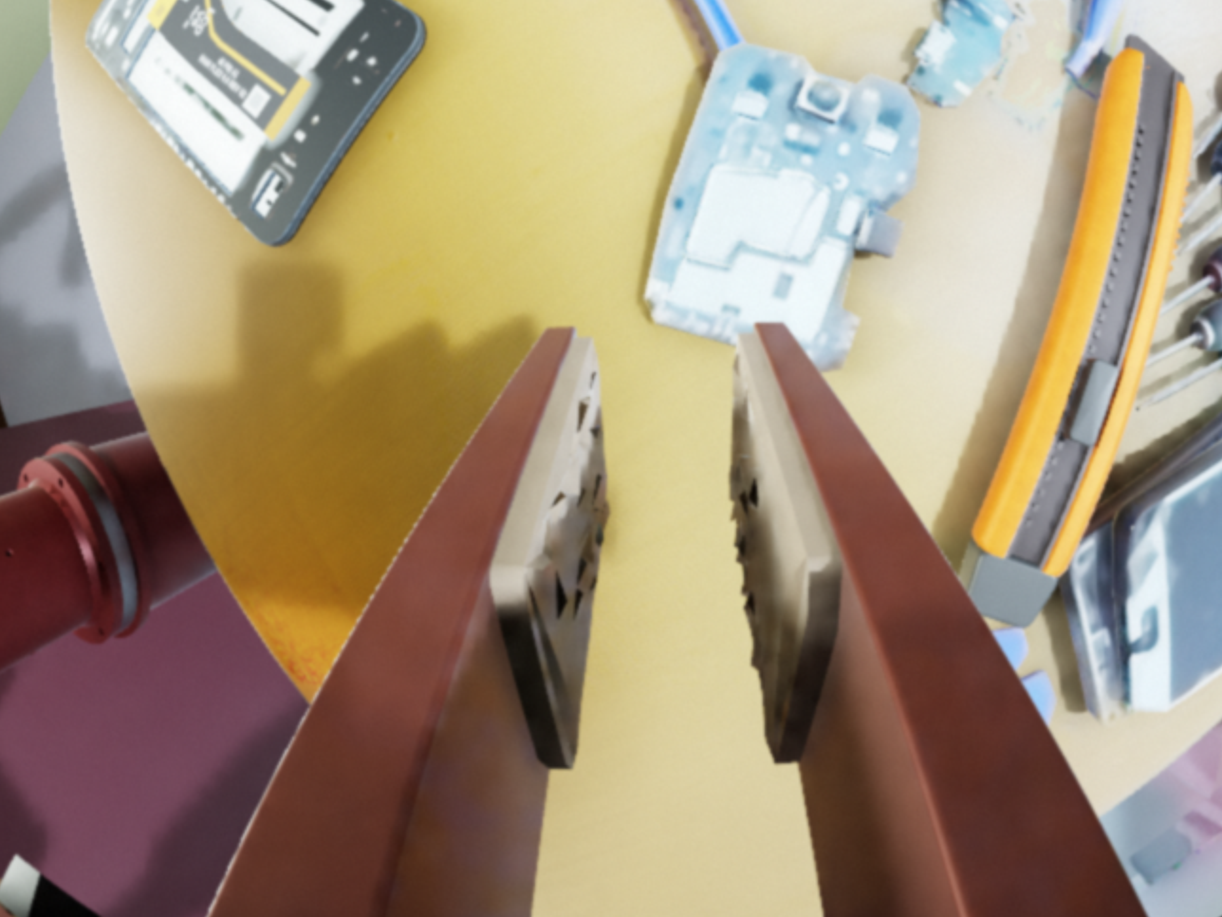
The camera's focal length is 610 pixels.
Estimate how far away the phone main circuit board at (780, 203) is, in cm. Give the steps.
Actual span: about 5.2 cm
Edges: (675, 173), (899, 238)
Apparent span = sqrt((899 - 675)^2 + (238 - 173)^2) = 233 px
Depth = focal length * actual span / apparent span = 610 * 5.2 / 233 = 13.6 cm
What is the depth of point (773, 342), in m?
0.062
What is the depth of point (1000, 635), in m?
0.146
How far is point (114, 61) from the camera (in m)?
0.132
